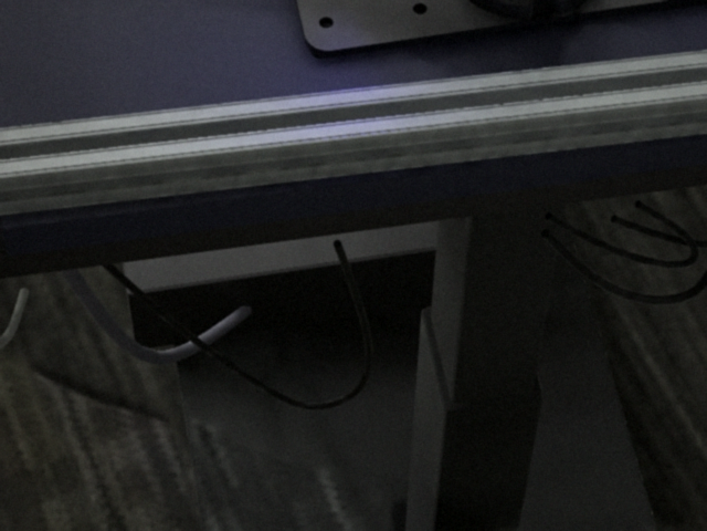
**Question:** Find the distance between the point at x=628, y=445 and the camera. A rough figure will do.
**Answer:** 162 cm

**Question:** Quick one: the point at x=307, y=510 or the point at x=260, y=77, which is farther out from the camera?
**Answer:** the point at x=307, y=510

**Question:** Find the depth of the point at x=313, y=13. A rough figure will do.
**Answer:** 82 cm

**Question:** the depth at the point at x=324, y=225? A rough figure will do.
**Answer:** 80 cm

